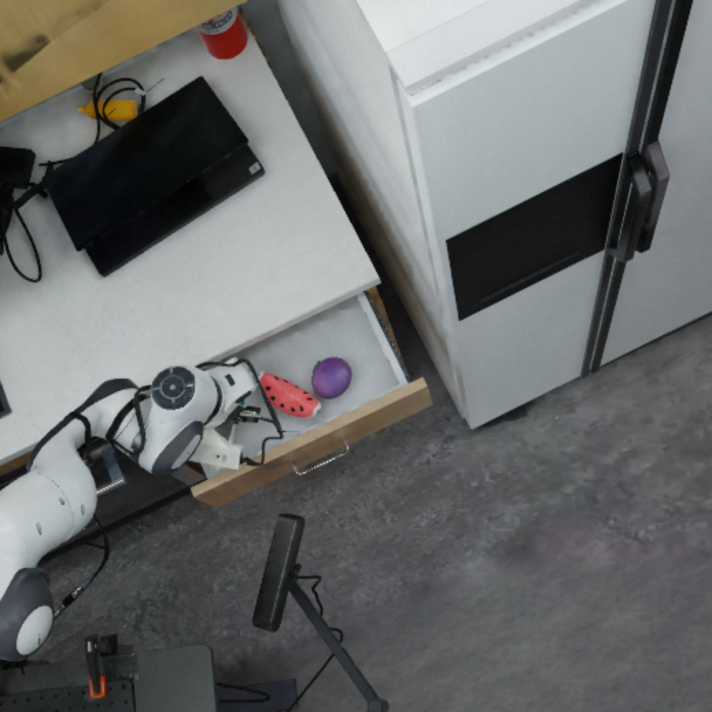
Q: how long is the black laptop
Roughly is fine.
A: Around 0.4 m, longest side.
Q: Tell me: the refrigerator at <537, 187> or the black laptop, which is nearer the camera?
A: Pretty sure it's the refrigerator.
